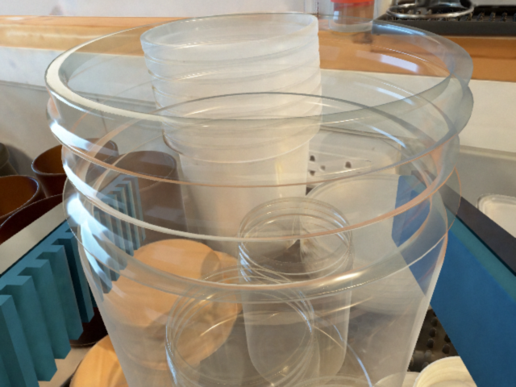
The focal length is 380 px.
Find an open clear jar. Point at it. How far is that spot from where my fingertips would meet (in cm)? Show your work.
Where the fingertips would meet: at (265, 205), depth ≈ 8.9 cm
Open clear jar: at (304, 211), depth ≈ 3.7 cm
Ahead = object depth − fingertip depth = 3.7 − 8.9 = -5.2 cm
Right of the fingertips ≈ 0.3 cm
Down from the fingertips ≈ -0.1 cm
Straight-line distance = √(ahead² + right² + down²) = √((-5.2)² + 0.3² + (-0.1)²) = 5.2 cm
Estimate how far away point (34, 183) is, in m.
0.300
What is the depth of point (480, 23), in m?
0.281
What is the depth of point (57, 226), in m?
0.062
